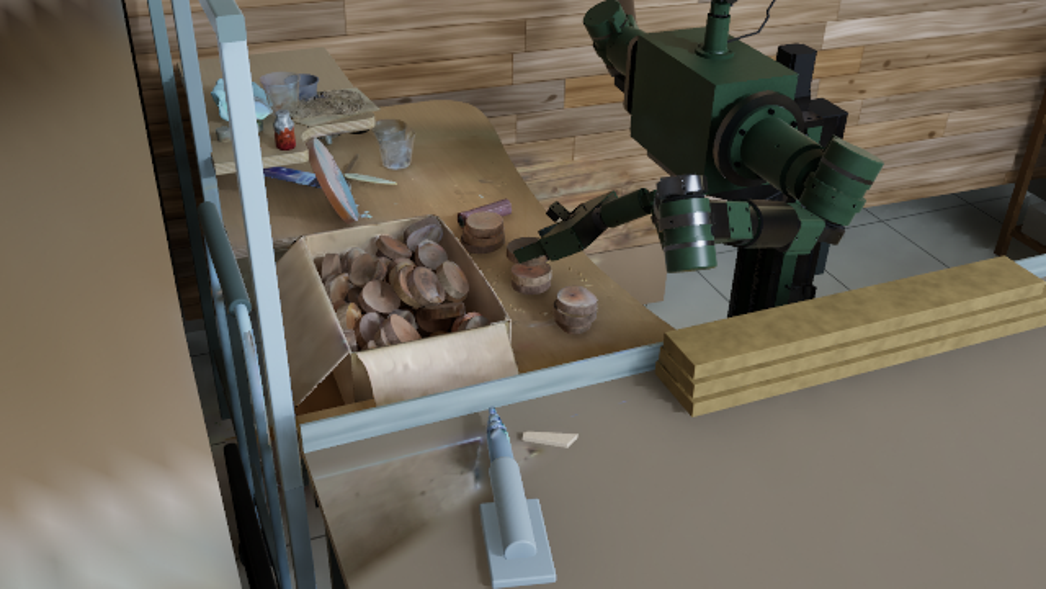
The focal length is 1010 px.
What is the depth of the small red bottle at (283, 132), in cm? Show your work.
Physical span: about 7.4 cm
Edges: (281, 109), (286, 150)
Span in pixels = sqrt((286 - 281)^2 + (150 - 109)^2) = 41 px
Distance = focal length * physical span / span in pixels = 1010 * 7.4 / 41 = 182.3 cm
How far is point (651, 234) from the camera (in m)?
3.08
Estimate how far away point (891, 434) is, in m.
1.31
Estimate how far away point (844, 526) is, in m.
1.17
